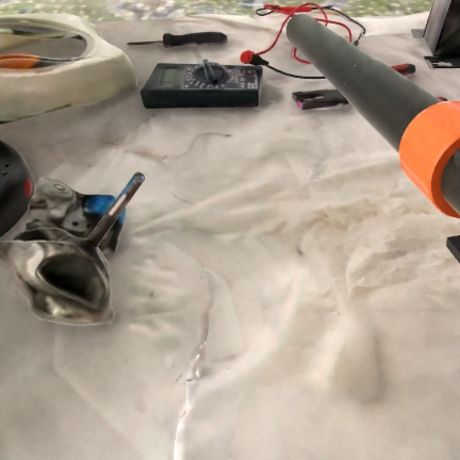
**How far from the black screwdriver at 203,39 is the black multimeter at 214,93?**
approx. 5.9 inches

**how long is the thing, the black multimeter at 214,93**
approx. 5.4 inches

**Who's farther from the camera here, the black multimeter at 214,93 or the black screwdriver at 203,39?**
the black screwdriver

